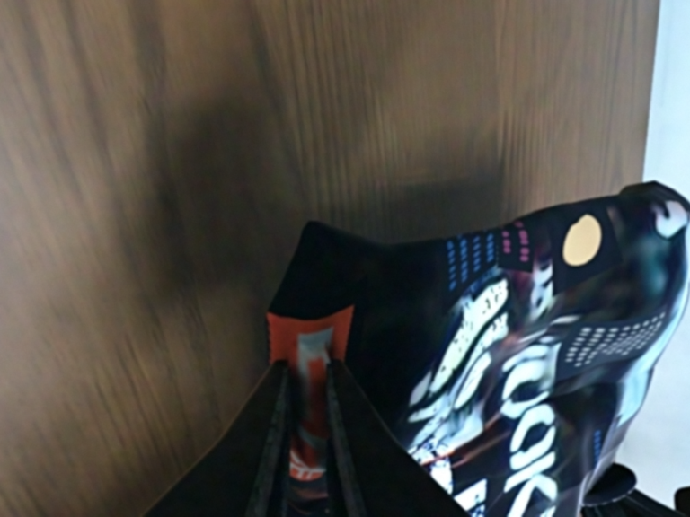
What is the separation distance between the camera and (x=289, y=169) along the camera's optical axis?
7.27 inches

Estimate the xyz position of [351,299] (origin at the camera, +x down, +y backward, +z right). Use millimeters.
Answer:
(10, -91, 1)

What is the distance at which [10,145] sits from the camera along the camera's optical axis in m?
0.11

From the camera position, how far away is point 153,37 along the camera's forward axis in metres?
0.14

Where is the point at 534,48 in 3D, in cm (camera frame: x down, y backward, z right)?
(-16.1, -31.6, 14.3)

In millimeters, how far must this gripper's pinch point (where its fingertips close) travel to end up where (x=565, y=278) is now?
117

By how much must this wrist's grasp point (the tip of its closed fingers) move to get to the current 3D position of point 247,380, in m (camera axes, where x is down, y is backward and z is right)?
(0.031, -0.093, -0.039)

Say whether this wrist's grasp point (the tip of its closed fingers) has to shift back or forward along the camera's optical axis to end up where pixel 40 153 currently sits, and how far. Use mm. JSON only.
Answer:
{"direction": "forward", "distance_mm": 24}

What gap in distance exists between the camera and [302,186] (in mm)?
191

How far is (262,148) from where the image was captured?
0.17 meters

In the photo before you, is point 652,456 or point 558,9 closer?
point 558,9

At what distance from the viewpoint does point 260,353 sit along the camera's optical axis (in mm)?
190

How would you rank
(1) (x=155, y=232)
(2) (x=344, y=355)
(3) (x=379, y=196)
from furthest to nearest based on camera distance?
(3) (x=379, y=196) > (1) (x=155, y=232) > (2) (x=344, y=355)

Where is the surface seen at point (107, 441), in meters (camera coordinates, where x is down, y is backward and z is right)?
(0.073, -0.147, -0.095)

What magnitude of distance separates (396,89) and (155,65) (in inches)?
5.22

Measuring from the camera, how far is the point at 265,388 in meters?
0.07

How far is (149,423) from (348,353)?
0.11 meters

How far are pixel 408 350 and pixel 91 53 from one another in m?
0.14

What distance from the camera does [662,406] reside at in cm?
64.3

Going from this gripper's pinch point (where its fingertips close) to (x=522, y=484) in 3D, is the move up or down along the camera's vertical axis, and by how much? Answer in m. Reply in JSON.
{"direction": "down", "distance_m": 0.076}

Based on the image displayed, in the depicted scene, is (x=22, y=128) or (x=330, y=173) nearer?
(x=22, y=128)

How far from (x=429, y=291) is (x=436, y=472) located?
0.09m

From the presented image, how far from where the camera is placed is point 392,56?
217 mm

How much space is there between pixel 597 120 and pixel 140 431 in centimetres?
47.9

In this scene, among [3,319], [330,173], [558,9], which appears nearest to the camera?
[3,319]

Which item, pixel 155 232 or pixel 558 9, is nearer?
pixel 155 232

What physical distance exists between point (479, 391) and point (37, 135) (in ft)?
0.63
